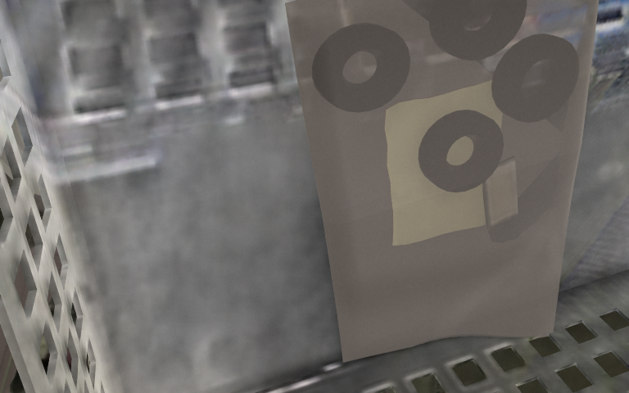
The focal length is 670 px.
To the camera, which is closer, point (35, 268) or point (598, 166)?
point (35, 268)

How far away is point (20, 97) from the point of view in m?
0.143

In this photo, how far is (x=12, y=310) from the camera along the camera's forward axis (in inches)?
4.38

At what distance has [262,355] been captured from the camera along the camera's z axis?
0.717 feet

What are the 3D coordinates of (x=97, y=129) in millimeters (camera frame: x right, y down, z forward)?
(-53, -16, 165)

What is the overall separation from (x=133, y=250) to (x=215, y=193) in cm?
2.7

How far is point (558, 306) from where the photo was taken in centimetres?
25.4

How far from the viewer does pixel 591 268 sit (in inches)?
10.31

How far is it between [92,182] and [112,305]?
0.039 meters

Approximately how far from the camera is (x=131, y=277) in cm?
18.7

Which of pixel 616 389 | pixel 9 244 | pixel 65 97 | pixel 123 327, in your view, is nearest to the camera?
pixel 9 244

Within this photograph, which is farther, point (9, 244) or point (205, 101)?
point (205, 101)

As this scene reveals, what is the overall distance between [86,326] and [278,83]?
7.9 cm

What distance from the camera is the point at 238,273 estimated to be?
0.200 meters

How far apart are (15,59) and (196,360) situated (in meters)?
0.106

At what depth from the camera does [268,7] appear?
6.57 inches

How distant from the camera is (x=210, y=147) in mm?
178

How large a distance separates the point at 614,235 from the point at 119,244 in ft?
0.604

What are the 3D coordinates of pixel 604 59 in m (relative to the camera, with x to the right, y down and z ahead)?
(0.093, -0.044, 0.216)

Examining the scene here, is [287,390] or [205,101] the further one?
[287,390]

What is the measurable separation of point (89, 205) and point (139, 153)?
0.062ft

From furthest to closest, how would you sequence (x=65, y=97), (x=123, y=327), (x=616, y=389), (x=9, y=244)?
(x=616, y=389)
(x=123, y=327)
(x=65, y=97)
(x=9, y=244)

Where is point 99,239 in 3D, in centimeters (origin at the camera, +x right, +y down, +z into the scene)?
(-5.7, 1.1, 17.8)
